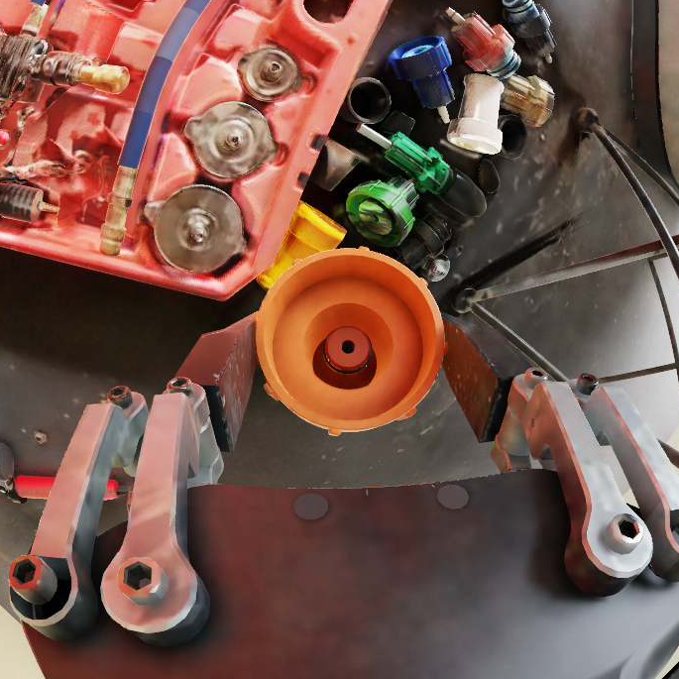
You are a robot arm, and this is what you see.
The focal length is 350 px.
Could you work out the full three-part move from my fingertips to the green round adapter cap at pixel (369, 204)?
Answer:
0.030 metres to the right, 0.027 metres up and 0.170 metres forward.
